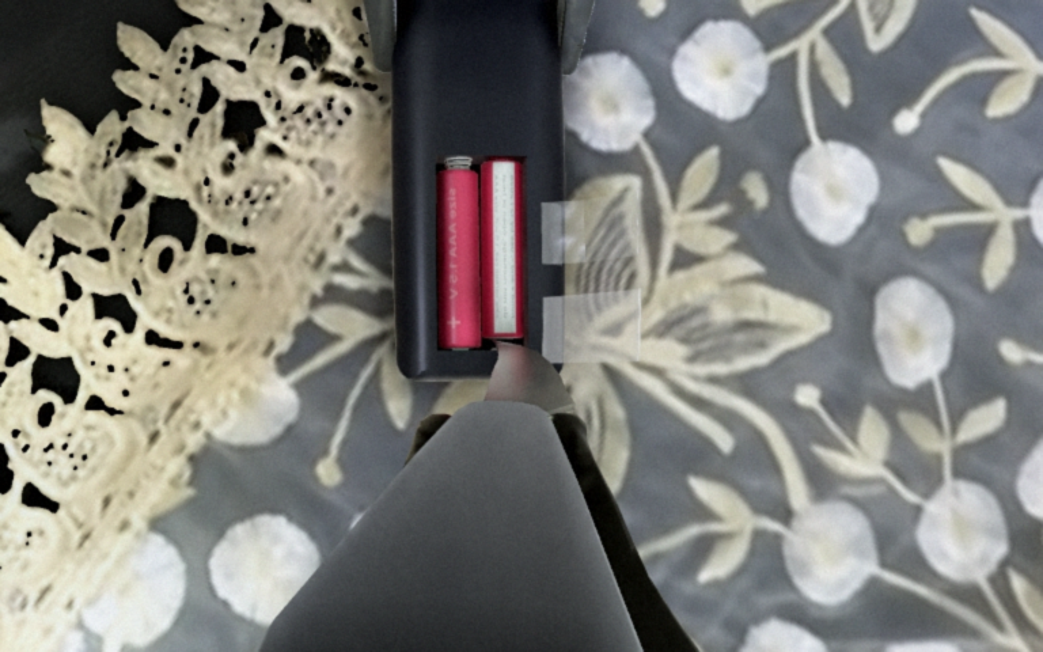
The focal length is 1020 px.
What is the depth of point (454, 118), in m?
0.245
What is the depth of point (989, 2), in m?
0.287
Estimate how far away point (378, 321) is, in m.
0.264
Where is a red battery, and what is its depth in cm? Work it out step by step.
Position in the image: (461, 247)
Opposite edges: (437, 260), (479, 259)
Apparent size = sqrt((479 - 437)^2 + (260 - 259)^2) = 42 px
Physical size: about 1.0 cm
Depth = focal length * physical size / apparent size = 1020 * 1.0 / 42 = 24.3 cm
